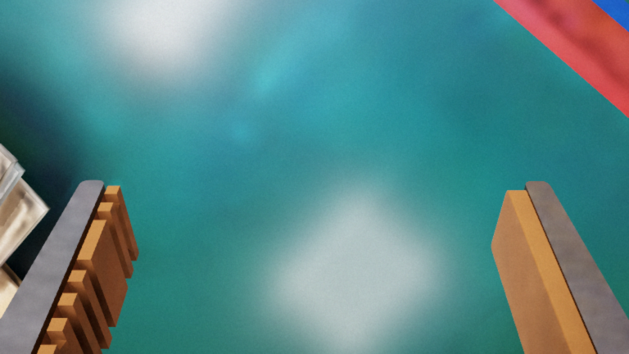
The estimated depth of the spot at (x=511, y=235) from the camera is 93 millimeters.
The real-world distance between the spot at (x=2, y=218) and the spot at (x=564, y=283) is approximately 189 millimeters.
The depth of the spot at (x=2, y=218) is 202 millimeters.
The distance from the camera to the spot at (x=55, y=324) is 73 millimeters.
Relative to the camera, the spot at (x=590, y=268) sits at a depth of 81 millimeters.
The spot at (x=53, y=255) has a depth from the camera of 83 millimeters.
The real-world distance between the spot at (x=511, y=235) and the spot at (x=55, y=324) is approximately 68 millimeters.
